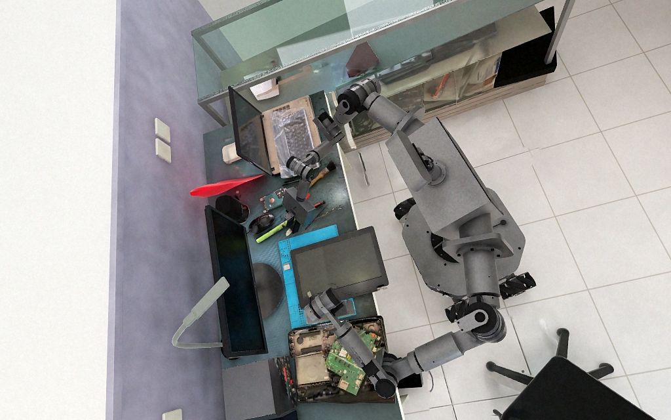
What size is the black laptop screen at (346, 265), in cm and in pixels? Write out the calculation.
Physical span ≈ 32.5 cm
Edge pixels: (299, 280), (376, 257)
Apparent span = √((376 − 299)² + (280 − 257)²) = 80 px
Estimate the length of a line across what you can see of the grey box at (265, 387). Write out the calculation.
Physical span ≈ 24.5 cm
Edge pixels: (223, 393), (293, 384)
Apparent span = √((293 − 223)² + (393 − 384)²) = 71 px
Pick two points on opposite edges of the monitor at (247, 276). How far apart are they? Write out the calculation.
Physical span ≈ 51.2 cm
Edge pixels: (240, 224), (258, 354)
Apparent span = √((258 − 240)² + (354 − 224)²) = 131 px
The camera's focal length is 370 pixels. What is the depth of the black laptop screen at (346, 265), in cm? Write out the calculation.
Distance = focal length × physical span ÷ apparent span = 370 × 32.5 ÷ 80 = 150.3 cm
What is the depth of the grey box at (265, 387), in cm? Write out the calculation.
Distance = focal length × physical span ÷ apparent span = 370 × 24.5 ÷ 71 = 127.7 cm
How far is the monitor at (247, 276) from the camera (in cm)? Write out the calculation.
Distance = focal length × physical span ÷ apparent span = 370 × 51.2 ÷ 131 = 144.6 cm
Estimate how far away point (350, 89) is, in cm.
118.5
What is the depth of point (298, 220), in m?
1.452
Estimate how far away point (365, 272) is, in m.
1.409
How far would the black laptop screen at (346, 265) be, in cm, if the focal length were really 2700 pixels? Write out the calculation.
Distance = focal length × physical span ÷ apparent span = 2700 × 32.5 ÷ 80 = 1096.9 cm
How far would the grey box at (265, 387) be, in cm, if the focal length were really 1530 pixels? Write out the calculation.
Distance = focal length × physical span ÷ apparent span = 1530 × 24.5 ÷ 71 = 528.0 cm
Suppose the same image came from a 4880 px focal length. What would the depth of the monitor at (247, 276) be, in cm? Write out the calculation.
Distance = focal length × physical span ÷ apparent span = 4880 × 51.2 ÷ 131 = 1907.3 cm
